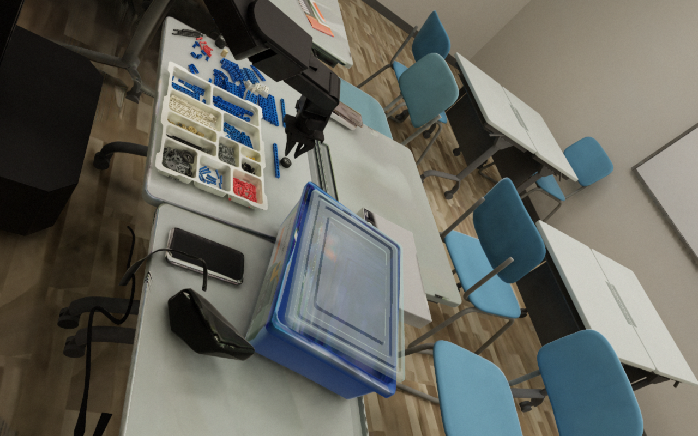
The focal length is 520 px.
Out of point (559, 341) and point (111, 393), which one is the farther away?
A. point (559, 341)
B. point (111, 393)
A
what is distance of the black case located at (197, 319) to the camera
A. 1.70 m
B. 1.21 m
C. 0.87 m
C
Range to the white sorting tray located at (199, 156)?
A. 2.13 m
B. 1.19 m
B
